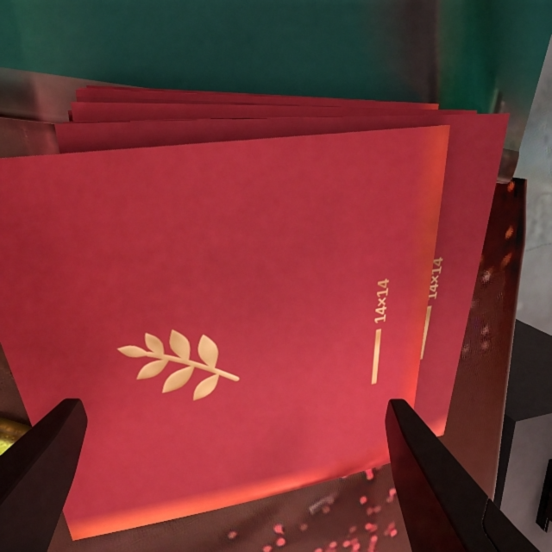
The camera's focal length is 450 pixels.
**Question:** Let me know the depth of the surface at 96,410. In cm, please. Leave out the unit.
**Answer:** 14.9

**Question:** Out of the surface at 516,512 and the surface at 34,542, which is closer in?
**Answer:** surface at 34,542

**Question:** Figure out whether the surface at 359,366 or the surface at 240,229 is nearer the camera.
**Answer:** surface at 240,229

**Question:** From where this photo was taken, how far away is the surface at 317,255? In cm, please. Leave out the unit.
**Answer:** 14.6

